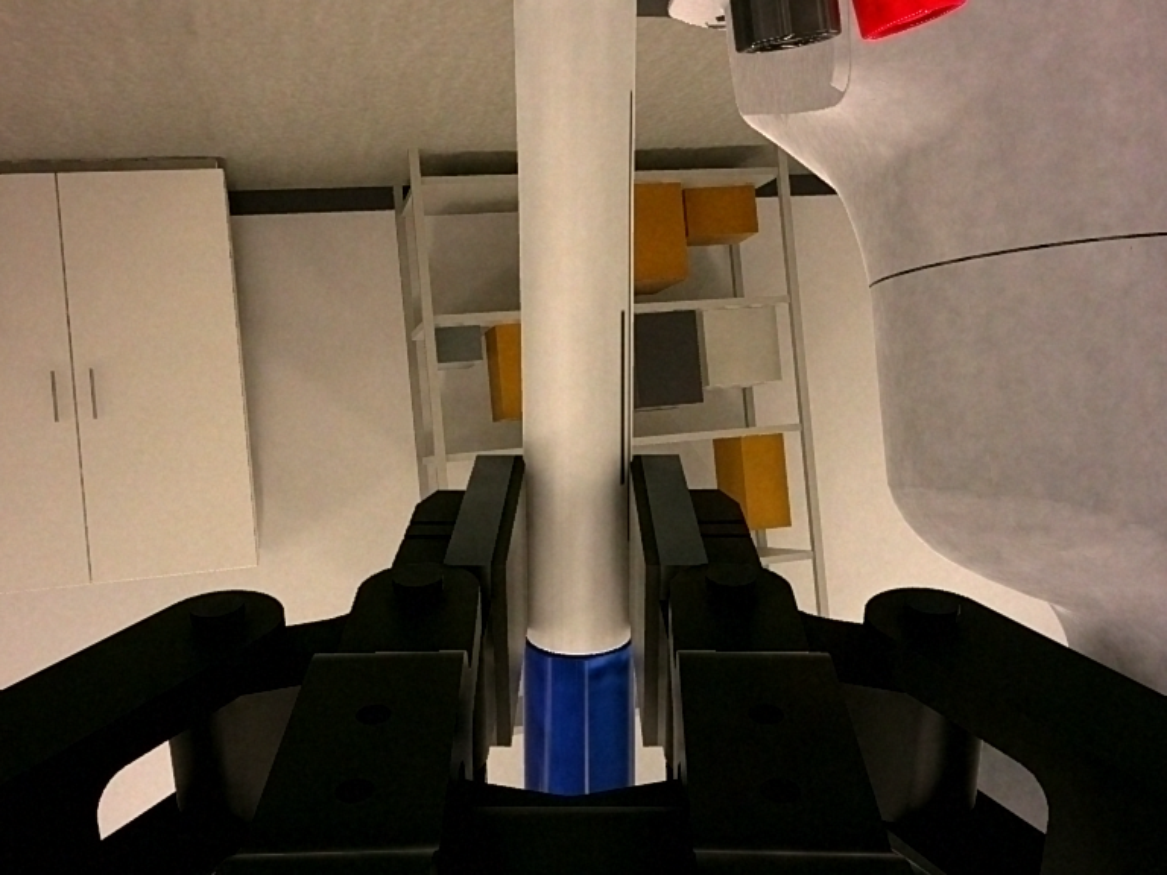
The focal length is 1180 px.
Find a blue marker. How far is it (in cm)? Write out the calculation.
Location: (596, 104)
Endpoints: (521, 327), (633, 327)
Size in the image = 633 − 521 = 112 px
Physical size ≈ 1.4 cm
Distance from the camera = focal length × physical size ÷ size in the image = 1180 × 1.4 ÷ 112 = 14.8 cm
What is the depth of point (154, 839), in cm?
11.0
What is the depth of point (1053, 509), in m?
0.329
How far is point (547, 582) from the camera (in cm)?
15.0
